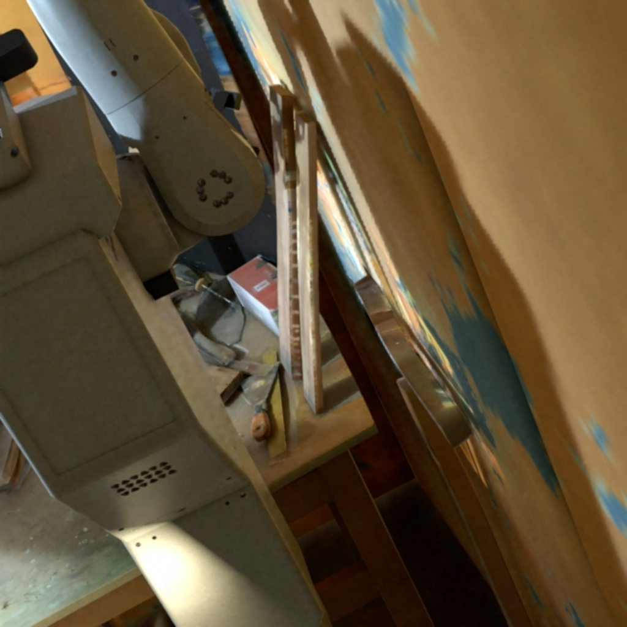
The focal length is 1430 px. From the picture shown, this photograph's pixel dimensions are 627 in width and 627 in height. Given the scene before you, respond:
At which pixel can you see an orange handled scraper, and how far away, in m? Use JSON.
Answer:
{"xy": [253, 388], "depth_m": 2.365}

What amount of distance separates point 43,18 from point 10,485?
1.059m

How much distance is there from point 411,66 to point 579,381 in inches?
12.60

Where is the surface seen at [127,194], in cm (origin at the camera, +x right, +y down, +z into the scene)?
(-21.5, -13.7, 164.4)

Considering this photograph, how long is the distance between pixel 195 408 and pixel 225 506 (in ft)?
0.905

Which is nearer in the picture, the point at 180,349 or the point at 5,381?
the point at 5,381

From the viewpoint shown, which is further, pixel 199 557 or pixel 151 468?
pixel 199 557

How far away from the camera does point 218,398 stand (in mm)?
1943

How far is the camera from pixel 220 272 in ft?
8.830

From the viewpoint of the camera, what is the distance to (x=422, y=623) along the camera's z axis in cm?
241.4

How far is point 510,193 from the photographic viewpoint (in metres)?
1.169

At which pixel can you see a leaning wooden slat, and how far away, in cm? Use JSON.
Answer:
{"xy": [307, 294], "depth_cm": 214.4}

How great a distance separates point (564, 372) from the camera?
4.304 feet

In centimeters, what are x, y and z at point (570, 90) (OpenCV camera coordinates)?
(16.1, -13.9, 89.3)

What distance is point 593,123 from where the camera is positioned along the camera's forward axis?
34.78 inches

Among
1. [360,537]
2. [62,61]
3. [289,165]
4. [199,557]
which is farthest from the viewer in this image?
[62,61]

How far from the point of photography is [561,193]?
1.028m

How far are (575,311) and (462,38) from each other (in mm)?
244

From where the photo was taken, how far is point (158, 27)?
1.642 m
